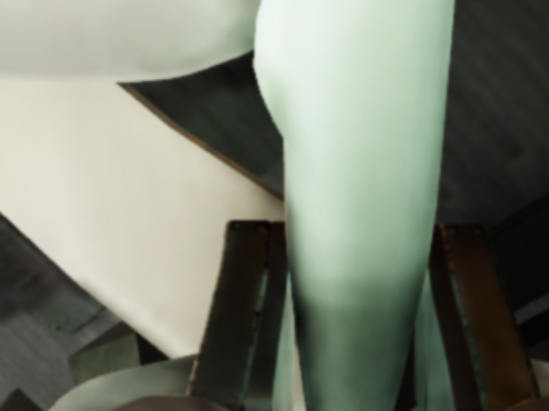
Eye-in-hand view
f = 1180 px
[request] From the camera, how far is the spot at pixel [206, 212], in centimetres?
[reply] 14.8
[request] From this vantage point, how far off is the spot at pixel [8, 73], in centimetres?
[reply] 11.3
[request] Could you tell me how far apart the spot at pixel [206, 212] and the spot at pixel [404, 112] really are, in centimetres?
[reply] 5.7
